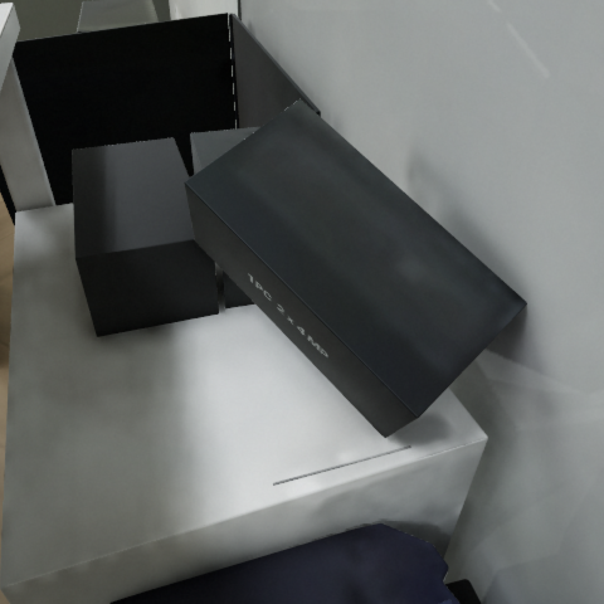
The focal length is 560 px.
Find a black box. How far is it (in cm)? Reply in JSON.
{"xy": [154, 278], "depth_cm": 43.3}
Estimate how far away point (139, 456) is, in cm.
36.1
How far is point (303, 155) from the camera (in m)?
0.36
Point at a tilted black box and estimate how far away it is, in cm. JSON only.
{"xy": [429, 296], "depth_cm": 32.7}
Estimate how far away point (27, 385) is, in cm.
41.1
